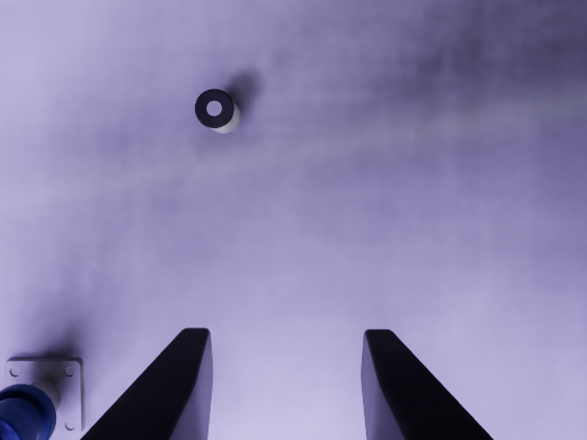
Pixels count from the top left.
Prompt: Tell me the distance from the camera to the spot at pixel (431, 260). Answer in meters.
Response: roughly 0.137 m

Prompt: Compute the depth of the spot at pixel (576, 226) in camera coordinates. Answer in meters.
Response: roughly 0.136 m

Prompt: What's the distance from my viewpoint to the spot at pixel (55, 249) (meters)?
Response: roughly 0.135 m

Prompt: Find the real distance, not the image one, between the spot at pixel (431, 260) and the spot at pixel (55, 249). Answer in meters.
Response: roughly 0.086 m

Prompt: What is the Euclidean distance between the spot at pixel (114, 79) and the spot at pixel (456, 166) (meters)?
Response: roughly 0.080 m

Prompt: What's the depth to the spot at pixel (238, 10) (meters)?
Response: roughly 0.131 m

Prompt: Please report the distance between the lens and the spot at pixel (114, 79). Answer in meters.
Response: roughly 0.132 m

